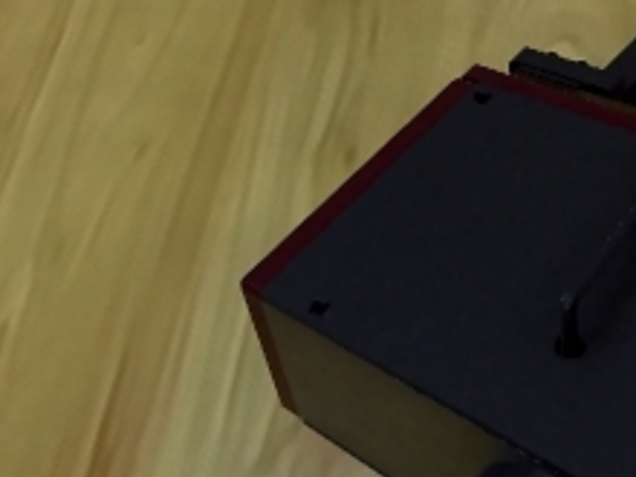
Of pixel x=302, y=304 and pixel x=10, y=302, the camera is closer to pixel x=302, y=304.
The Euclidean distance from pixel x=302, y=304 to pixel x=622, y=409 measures 6.2 cm.
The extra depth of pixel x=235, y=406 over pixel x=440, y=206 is 10.9 cm.
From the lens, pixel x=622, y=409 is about 17.1 cm away.
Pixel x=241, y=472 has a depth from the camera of 30.9 cm.
